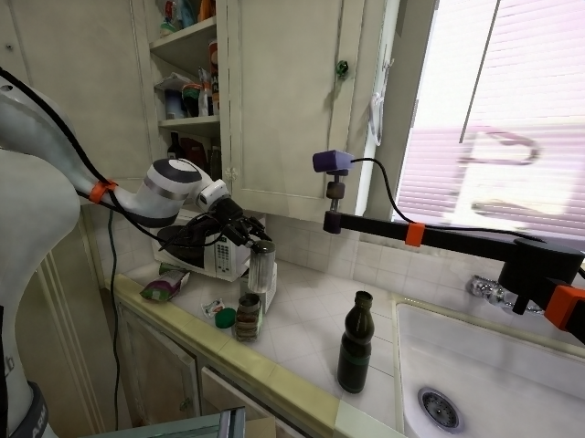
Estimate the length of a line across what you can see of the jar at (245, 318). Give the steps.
Physical size ≈ 7.9 cm
Edges: (235, 318), (262, 318)
Size in the image = 262 - 235 = 27 px
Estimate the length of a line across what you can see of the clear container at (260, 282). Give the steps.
Physical size ≈ 6.4 cm
Edges: (249, 271), (273, 272)
Size in the image = sqrt((273 - 249)^2 + (272 - 271)^2) = 24 px
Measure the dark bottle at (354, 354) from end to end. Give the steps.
Physical size ≈ 23.5 cm
Edges: (348, 392), (365, 291)
Size in the image = sqrt((365 - 348)^2 + (392 - 291)^2) = 102 px
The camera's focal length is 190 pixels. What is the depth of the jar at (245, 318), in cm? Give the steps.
Distance = focal length * physical size / size in the image = 190 * 7.9 / 27 = 55.6 cm
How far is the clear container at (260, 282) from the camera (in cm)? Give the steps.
Distance = focal length * physical size / size in the image = 190 * 6.4 / 24 = 50.7 cm
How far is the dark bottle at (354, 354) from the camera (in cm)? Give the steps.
Distance = focal length * physical size / size in the image = 190 * 23.5 / 102 = 43.8 cm
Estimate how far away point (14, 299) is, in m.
0.163
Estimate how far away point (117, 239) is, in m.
0.784
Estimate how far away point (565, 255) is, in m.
0.206
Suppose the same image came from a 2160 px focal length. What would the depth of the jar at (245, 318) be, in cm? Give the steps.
Distance = focal length * physical size / size in the image = 2160 * 7.9 / 27 = 632.0 cm
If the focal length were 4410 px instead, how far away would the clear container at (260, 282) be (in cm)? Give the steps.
Distance = focal length * physical size / size in the image = 4410 * 6.4 / 24 = 1176.0 cm
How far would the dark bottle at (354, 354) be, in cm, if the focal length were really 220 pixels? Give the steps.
Distance = focal length * physical size / size in the image = 220 * 23.5 / 102 = 50.7 cm
